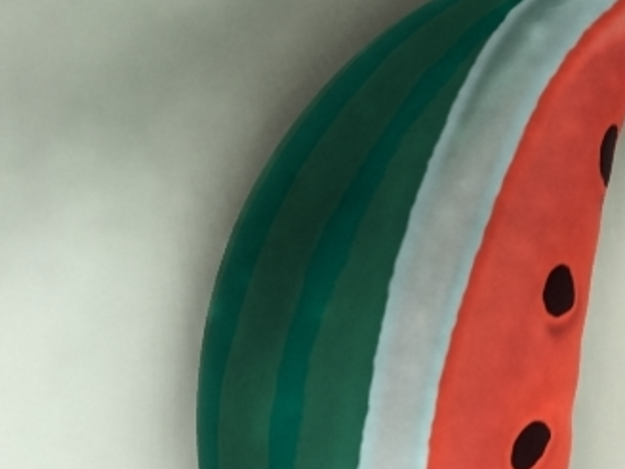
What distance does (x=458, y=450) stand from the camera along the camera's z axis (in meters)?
0.194

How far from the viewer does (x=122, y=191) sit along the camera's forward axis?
23.0cm

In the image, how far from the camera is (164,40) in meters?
0.226

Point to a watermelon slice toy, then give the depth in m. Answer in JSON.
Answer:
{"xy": [446, 237], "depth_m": 0.190}

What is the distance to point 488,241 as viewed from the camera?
192 millimetres

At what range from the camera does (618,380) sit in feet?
0.800

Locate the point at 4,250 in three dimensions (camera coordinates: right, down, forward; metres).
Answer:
(-0.049, 0.003, 0.230)

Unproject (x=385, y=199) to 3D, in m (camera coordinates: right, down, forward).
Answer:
(0.009, -0.005, 0.191)

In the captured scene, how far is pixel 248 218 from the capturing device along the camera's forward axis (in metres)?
0.207

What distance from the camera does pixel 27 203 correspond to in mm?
229

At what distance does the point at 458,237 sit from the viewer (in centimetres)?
19.0
